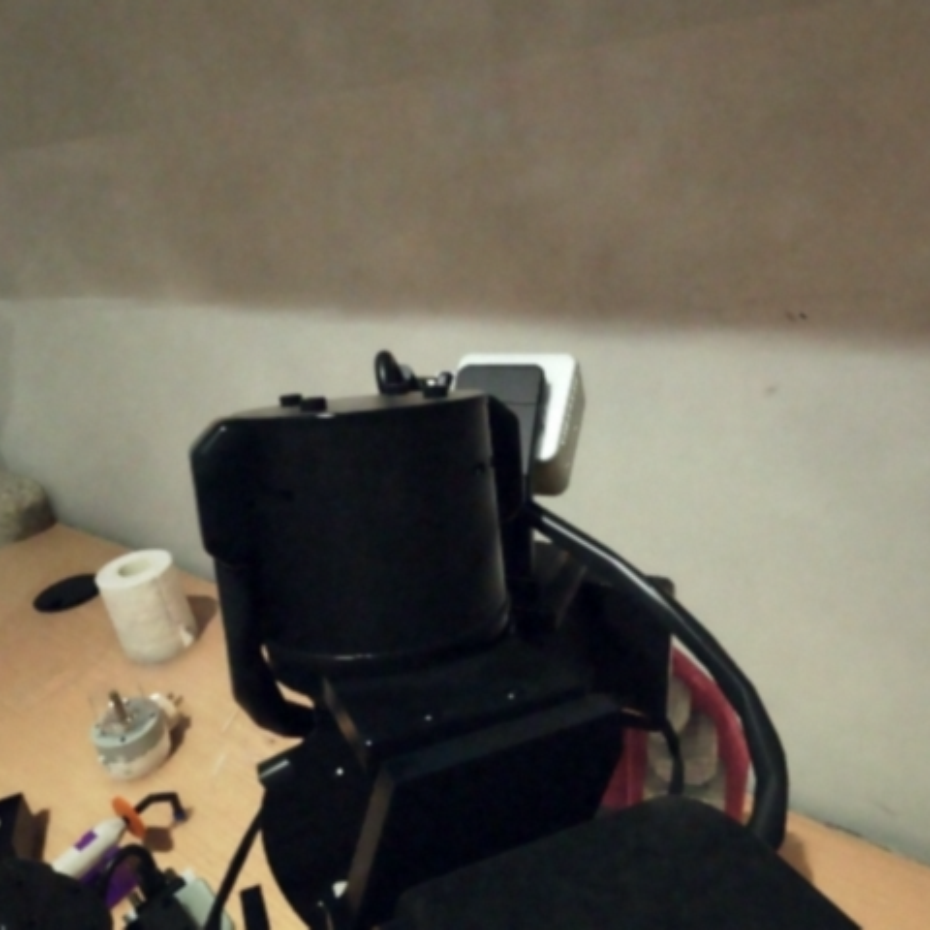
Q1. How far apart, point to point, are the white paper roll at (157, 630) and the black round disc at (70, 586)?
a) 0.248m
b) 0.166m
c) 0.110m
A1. a) 0.248m

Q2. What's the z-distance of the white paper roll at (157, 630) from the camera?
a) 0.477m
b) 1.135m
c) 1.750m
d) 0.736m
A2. d) 0.736m

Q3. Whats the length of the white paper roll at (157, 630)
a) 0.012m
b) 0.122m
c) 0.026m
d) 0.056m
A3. b) 0.122m

